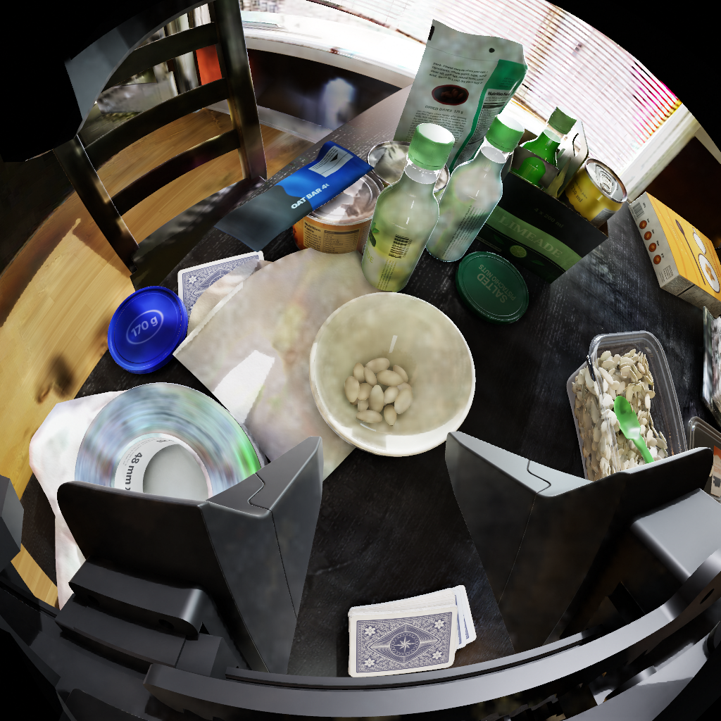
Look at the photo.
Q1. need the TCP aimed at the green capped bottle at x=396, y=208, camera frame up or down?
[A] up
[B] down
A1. [A] up

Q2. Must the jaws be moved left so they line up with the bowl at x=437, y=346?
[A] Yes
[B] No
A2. [B] No

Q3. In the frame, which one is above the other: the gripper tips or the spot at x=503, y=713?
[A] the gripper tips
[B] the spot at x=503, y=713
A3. [A] the gripper tips

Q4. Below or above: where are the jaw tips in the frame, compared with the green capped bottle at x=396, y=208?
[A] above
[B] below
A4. [B] below

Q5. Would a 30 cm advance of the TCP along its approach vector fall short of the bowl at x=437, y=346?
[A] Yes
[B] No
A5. [B] No

